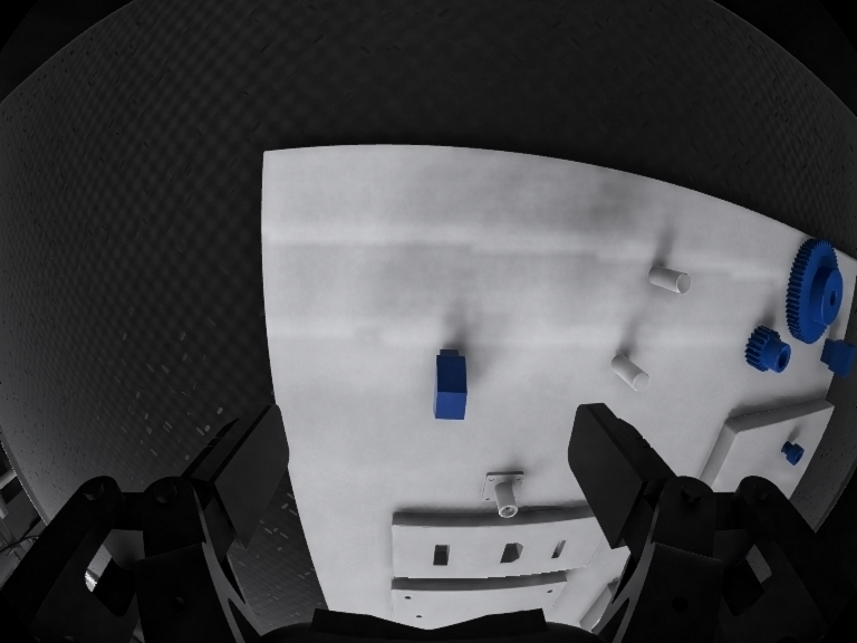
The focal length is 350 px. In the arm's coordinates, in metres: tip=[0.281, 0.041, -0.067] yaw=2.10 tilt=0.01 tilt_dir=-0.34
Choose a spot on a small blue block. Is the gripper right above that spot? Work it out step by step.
Small blue block: at (454, 374)
Where the gripper would land: (429, 378)
Offset right in the picture ≈ 0.008 m
Offset up in the picture ≈ 0.010 m
Picture right, in the arm's axes = (cos(yaw), sin(yaw)) = (cos(2.10), sin(2.10)) = (-0.505, 0.863)
Picture up, in the arm's axes = (-sin(yaw), cos(yaw)) = (-0.863, -0.505)
Move = offset right * picture right + offset up * picture up = 0.008 * (-0.505, 0.863) + 0.010 * (-0.863, -0.505) = (-0.013, 0.002) m
Goal = tip + move = (0.281, 0.041) + (-0.013, 0.002) = (0.268, 0.043) m
Distance to move = sqrt((-0.013)^2 + 0.002^2) = 0.013 m
Lined up (within 0.02 m)? 0.013 < 0.02, so yes
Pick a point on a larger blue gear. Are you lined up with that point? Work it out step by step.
Larger blue gear: at (820, 288)
Where the gripper would land: (429, 378)
Offset right in the picture ≈ 0.213 m
Offset up in the picture ≈ 0.047 m
Picture right, in the arm's axes = (cos(yaw), sin(yaw)) = (cos(2.10), sin(2.10)) = (-0.505, 0.863)
Picture up, in the arm's axes = (-sin(yaw), cos(yaw)) = (-0.863, -0.505)
Move = offset right * picture right + offset up * picture up = 0.213 * (-0.505, 0.863) + 0.047 * (-0.863, -0.505) = (-0.148, 0.160) m
Goal = tip + move = (0.281, 0.041) + (-0.148, 0.160) = (0.133, 0.201) m
Distance to move = sqrt((-0.148)^2 + 0.160^2) = 0.218 m
Lined up (within 0.02 m)? 0.218 >= 0.02, so no
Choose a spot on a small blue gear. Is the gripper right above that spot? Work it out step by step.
Small blue gear: at (767, 345)
Where the gripper would land: (429, 378)
Offset right in the picture ≈ 0.169 m
Offset up in the picture ≈ 0.014 m
Picture right, in the arm's axes = (cos(yaw), sin(yaw)) = (cos(2.10), sin(2.10)) = (-0.505, 0.863)
Picture up, in the arm's axes = (-sin(yaw), cos(yaw)) = (-0.863, -0.505)
Move = offset right * picture right + offset up * picture up = 0.169 * (-0.505, 0.863) + 0.014 * (-0.863, -0.505) = (-0.097, 0.139) m
Goal = tip + move = (0.281, 0.041) + (-0.097, 0.139) = (0.184, 0.180) m
Distance to move = sqrt((-0.097)^2 + 0.139^2) = 0.169 m
Lined up (within 0.02 m)? 0.169 >= 0.02, so no
